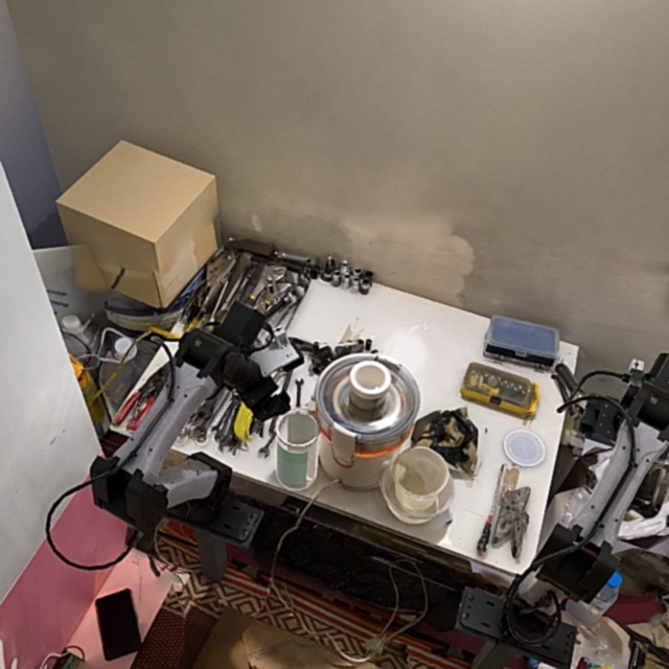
[request] Tell me how far into the scene the yellow bit set box @ x=494, y=381 sits, measured from the camera. No need to be exact. Tell me briefly.
[reply] Estimated at 1.7 m.
[request] Tell me the distance from the viewpoint to the clear plastic jar @ x=301, y=455. No need to be exact. Tell me briefly.
[reply] That's 1.4 m.
[request] So how far away from us is the spot at x=218, y=326 in this picture? No need to be exact. Tell me briefly.
[reply] Looks like 1.2 m.
[request] What's the depth to the black smartphone @ x=120, y=636? No need to be exact. Tell me briefly.
[reply] Its depth is about 1.6 m.
